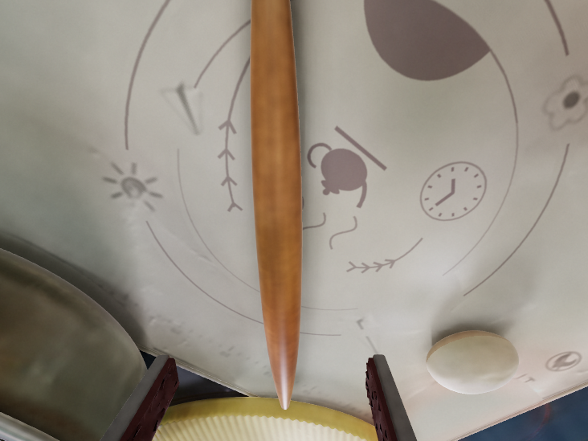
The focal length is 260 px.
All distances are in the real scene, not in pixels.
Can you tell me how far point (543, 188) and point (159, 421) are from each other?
0.772 feet

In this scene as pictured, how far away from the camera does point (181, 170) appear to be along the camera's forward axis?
0.520 ft

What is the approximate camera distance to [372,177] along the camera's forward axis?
0.154m

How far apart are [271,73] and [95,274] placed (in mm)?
196

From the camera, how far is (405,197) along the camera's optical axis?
0.159 meters

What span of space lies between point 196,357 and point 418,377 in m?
0.215

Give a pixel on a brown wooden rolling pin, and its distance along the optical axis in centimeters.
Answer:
[278, 210], 13.6 centimeters

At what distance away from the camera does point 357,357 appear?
0.787 ft

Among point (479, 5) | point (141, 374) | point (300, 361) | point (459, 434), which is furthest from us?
point (459, 434)

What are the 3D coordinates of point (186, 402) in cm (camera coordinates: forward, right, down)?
(28.4, -11.2, 19.4)

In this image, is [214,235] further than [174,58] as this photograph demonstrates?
Yes

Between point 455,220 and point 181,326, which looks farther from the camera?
point 181,326

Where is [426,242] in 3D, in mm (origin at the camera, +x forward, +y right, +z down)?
(175, 92, 15)

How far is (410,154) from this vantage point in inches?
5.76

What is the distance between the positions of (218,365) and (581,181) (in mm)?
313

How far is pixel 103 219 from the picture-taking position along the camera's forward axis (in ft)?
0.585

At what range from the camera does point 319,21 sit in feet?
0.389

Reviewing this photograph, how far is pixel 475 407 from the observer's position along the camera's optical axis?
274mm
